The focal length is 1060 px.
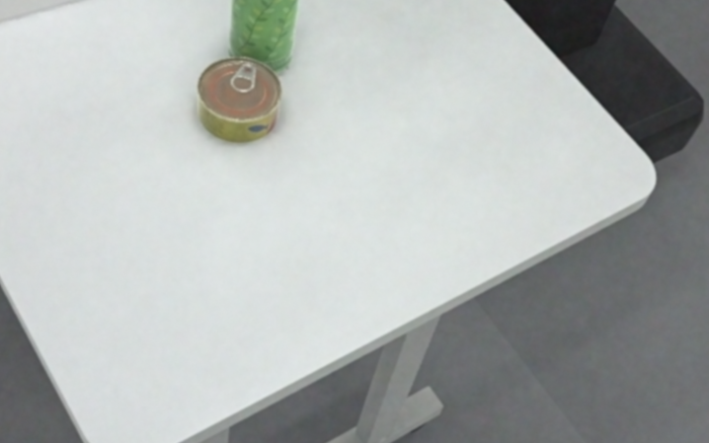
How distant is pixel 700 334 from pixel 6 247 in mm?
1345

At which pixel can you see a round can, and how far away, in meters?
(227, 111), 0.935 meters

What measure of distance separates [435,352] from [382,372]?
39.1 cm

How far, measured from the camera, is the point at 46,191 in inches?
35.39

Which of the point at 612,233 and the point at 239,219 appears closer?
the point at 239,219

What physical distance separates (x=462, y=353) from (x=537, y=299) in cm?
18.3

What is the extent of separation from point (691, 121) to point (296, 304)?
1.205 metres

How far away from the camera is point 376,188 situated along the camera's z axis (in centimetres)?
94.8

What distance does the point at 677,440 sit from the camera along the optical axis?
173.5 centimetres

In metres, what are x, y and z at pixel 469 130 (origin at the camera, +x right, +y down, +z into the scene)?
(0.109, -0.086, 1.001)

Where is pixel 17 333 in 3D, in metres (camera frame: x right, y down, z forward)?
(-0.526, 0.175, 1.677)

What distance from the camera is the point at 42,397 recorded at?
63.95 inches

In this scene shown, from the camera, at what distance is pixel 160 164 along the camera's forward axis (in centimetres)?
93.1

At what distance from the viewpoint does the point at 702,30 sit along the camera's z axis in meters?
2.316

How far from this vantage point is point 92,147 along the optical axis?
931 mm

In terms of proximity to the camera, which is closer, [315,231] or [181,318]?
[181,318]

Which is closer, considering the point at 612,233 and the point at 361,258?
the point at 361,258

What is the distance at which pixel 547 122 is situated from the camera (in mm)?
1020
